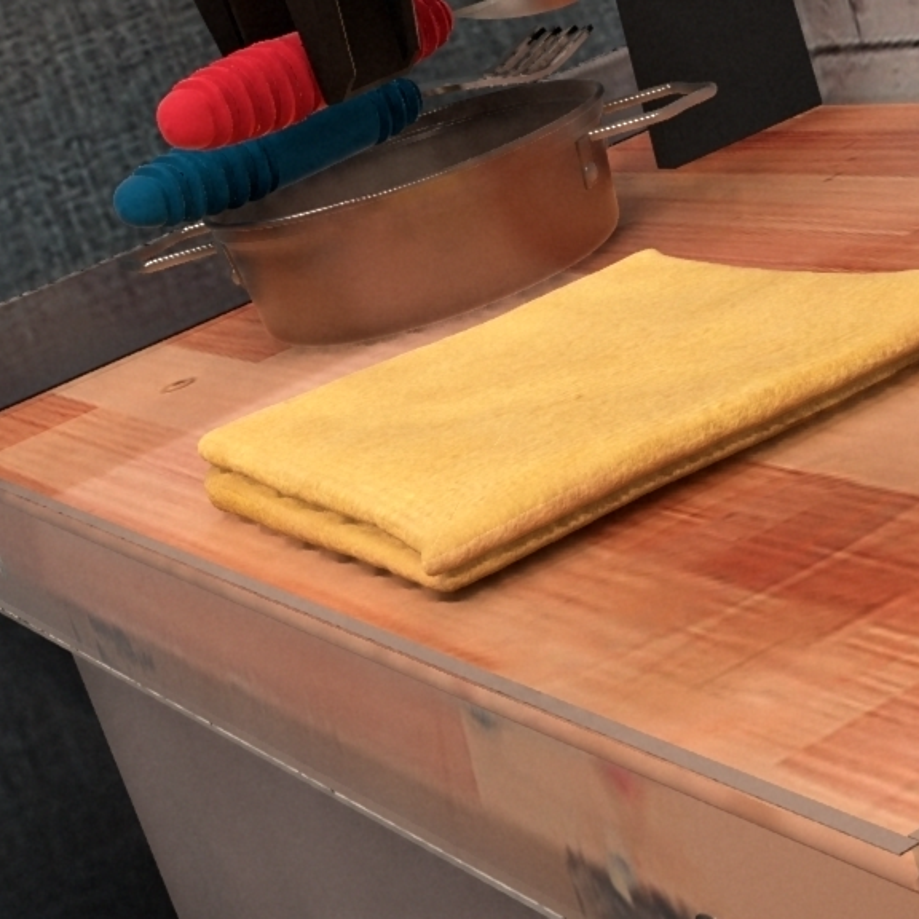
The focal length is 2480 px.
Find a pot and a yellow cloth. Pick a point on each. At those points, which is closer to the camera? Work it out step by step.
Pot: at (465, 214), depth ~ 56.2 cm
Yellow cloth: at (690, 367), depth ~ 43.1 cm
Depths: 43.1 < 56.2
Answer: yellow cloth
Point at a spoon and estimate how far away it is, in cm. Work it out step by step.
Location: (230, 99)
Edge pixels: (161, 130), (310, 69)
Size in pixels = sqrt((310 - 161)**2 + (130 - 69)**2) = 161 px
True size ~ 3.6 cm
Depth = focal length * true size / size in pixels = 2480 * 3.6 / 161 = 55.5 cm
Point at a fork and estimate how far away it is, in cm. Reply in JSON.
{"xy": [383, 109], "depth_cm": 61.3}
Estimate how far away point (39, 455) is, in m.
0.573
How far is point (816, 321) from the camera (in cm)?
44.0
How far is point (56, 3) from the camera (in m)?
0.632
